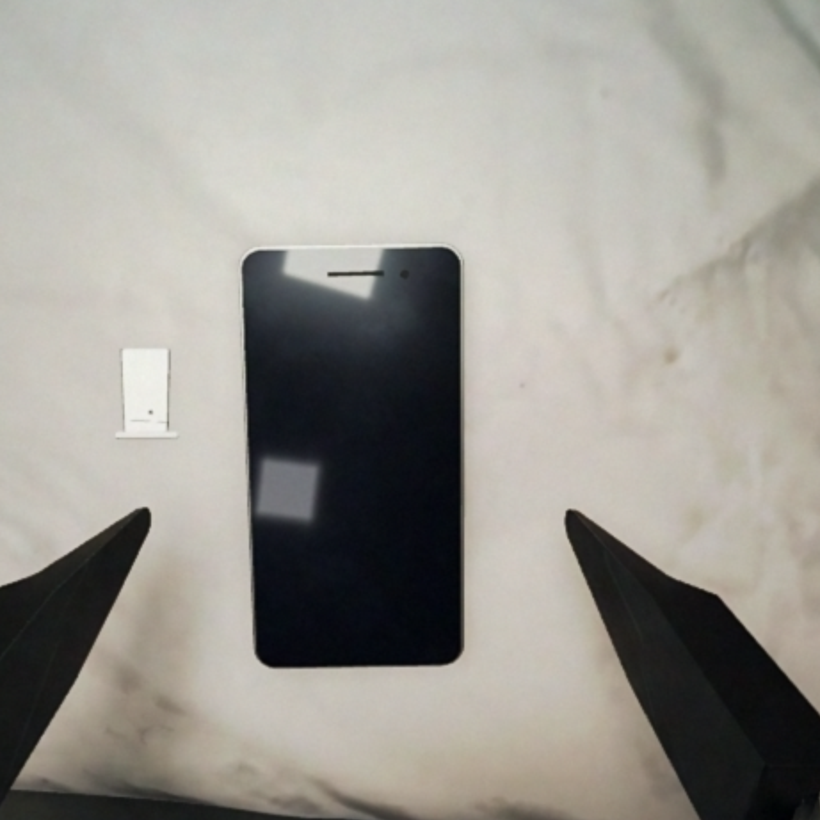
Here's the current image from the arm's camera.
Whether the white sim tray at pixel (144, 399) is to the gripper's right. (Y/N) -> N.
How far forward until the jaws are level with the white sim tray? -> About 4.4 cm.
where's point (689, 225) from the tool tip, lateral vertical and depth -> Right 11.5 cm, then up 6.7 cm, then forward 5.8 cm.
Gripper tips nearest to point (41, 171) or the smartphone? -> The smartphone.
